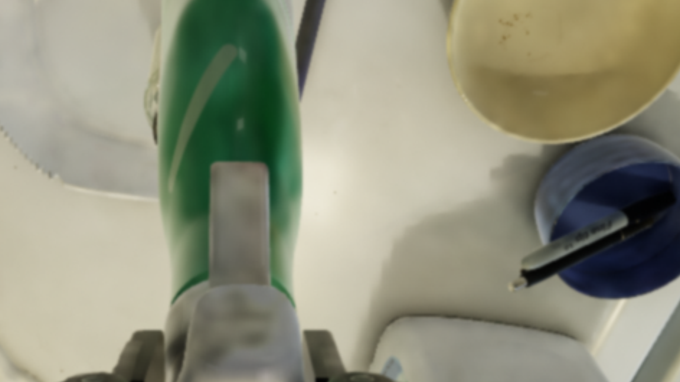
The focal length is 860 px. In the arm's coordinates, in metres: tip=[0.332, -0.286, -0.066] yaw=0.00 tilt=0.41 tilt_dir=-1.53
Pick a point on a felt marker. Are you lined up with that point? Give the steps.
Felt marker: at (535, 255)
Going straight down, the gripper lands at: (231, 303)
Gap right in the image ≈ 0.192 m
Gap up in the image ≈ -0.173 m, after correcting for the viewing angle (in raw pixels, the point is above the landing spot)
Image right, in the arm's axes = (cos(yaw), sin(yaw)) = (cos(0.00), sin(0.00)) = (1.000, 0.000)
Image up, in the arm's axes = (-sin(yaw), cos(yaw)) = (0.000, 1.000)
Move = gap right × image right + gap up × image up = 0.192 × (1.000, 0.000) + (-0.173) × (0.000, 1.000) = (0.192, -0.173) m
Goal = tip + move = (0.332, -0.286) + (0.192, -0.173) = (0.524, -0.459) m
Length of the move = √(0.192² + (-0.173)²) = 0.258 m
Lined up (within 0.02 m)? 0.258 ≥ 0.02, so no
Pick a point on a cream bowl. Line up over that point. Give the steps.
Cream bowl: at (538, 12)
Going straight down, the gripper lands at: (231, 303)
Gap right in the image ≈ 0.189 m
Gap up in the image ≈ -0.036 m, after correcting for the viewing angle (in raw pixels, the point is above the landing spot)
Image right, in the arm's axes = (cos(yaw), sin(yaw)) = (cos(0.00), sin(0.00)) = (1.000, 0.000)
Image up, in the arm's axes = (-sin(yaw), cos(yaw)) = (0.000, 1.000)
Move = gap right × image right + gap up × image up = 0.189 × (1.000, 0.000) + (-0.036) × (0.000, 1.000) = (0.189, -0.036) m
Goal = tip + move = (0.332, -0.286) + (0.189, -0.036) = (0.521, -0.322) m
Length of the move = √(0.189² + (-0.036)²) = 0.192 m
Already lined up (within 0.02 m)? 0.192 ≥ 0.02, so no
